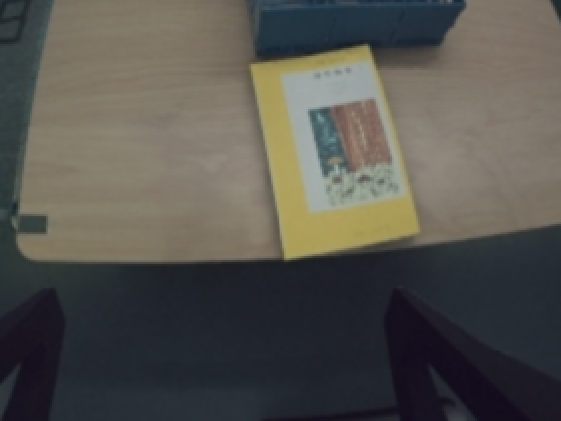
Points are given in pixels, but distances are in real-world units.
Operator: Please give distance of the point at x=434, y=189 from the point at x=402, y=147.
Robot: approximately 61 millimetres
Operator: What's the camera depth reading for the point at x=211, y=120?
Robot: approximately 463 millimetres
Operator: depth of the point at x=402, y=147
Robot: approximately 482 millimetres
